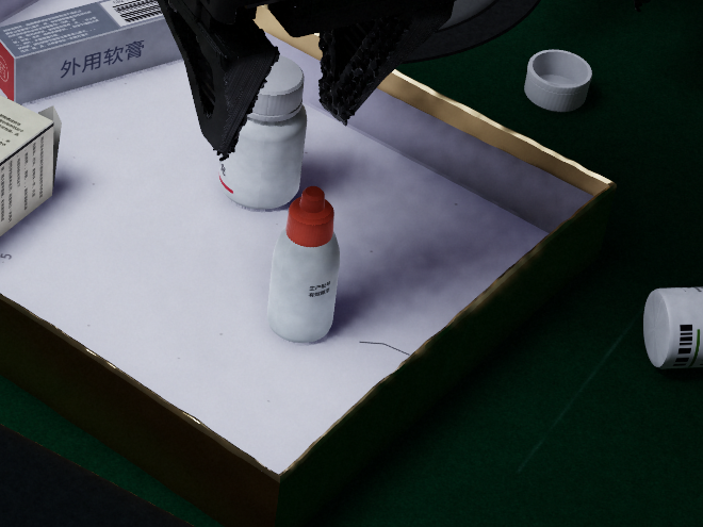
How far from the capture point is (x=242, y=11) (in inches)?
29.13

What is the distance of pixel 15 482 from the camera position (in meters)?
0.78

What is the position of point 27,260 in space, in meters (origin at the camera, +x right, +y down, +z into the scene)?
(-0.136, -0.001, 0.884)

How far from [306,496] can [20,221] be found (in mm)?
203

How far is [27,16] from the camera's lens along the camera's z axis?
1017mm

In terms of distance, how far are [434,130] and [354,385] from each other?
0.15m

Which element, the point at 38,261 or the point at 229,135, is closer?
the point at 229,135

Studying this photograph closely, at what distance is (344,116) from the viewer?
0.82 metres

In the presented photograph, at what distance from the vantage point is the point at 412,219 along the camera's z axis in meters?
0.93

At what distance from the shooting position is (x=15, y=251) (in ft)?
2.91

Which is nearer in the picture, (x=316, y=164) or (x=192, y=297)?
(x=192, y=297)

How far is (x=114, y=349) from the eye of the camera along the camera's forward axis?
849 mm

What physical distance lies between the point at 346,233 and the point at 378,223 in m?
0.02

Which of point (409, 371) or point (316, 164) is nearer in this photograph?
point (409, 371)

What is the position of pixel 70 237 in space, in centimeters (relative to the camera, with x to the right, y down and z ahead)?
(-11.9, -1.1, 89.8)

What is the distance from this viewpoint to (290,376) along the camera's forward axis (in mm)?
849

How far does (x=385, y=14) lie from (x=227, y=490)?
183mm

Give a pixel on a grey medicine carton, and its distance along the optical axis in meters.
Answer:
(34, 66), 0.954 meters
